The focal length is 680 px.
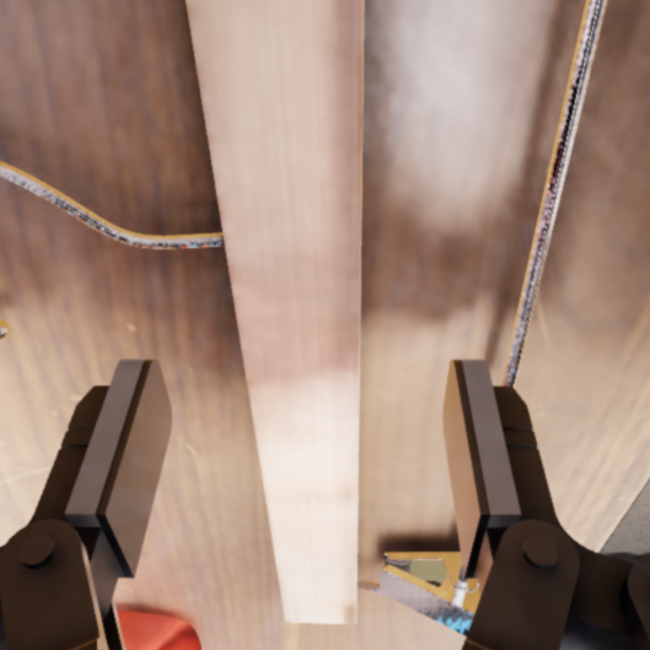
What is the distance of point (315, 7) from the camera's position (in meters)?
0.104

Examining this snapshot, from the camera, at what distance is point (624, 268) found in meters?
0.155

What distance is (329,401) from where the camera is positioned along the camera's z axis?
0.551ft

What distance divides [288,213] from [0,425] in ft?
0.396

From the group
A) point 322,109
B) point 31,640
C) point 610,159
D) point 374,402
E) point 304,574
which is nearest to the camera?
point 31,640

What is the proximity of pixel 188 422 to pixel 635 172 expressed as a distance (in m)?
0.133

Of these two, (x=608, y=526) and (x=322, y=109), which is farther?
(x=608, y=526)

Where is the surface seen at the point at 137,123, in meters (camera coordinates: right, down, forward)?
(-0.036, -0.039, 0.133)

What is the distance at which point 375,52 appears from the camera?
0.122m

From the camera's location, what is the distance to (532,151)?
0.443 ft

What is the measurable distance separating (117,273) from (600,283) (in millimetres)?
113

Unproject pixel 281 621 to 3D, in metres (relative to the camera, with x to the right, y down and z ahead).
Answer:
(-0.018, 0.126, 0.288)

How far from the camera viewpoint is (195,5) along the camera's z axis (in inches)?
4.13

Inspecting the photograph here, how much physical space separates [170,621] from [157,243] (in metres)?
0.196

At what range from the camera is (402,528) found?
0.236 meters

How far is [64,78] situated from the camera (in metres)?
0.127

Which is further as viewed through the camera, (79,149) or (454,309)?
(454,309)

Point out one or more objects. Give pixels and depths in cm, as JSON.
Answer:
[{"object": "wooden hanger", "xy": [283, 214], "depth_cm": 13.1}]
